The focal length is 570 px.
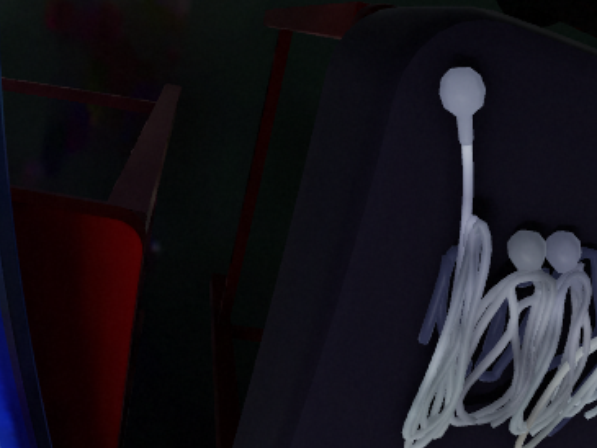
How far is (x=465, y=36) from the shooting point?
17.9cm

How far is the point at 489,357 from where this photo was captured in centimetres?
21.1

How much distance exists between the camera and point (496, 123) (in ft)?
0.622

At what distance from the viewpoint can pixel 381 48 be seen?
0.654ft

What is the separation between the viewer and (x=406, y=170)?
0.626 ft

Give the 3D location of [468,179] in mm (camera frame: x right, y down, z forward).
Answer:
(58, -15, 186)

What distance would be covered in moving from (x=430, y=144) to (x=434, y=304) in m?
0.060

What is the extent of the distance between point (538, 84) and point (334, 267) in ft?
0.332

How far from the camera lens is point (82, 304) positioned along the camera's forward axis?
252mm

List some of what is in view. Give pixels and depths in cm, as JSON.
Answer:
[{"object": "red stool", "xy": [87, 358], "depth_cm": 26.3}]

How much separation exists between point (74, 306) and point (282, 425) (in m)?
0.112

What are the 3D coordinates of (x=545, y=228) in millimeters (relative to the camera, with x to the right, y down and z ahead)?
(97, 2, 209)

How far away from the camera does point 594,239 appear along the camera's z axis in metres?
0.216

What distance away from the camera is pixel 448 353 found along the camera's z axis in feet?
0.694
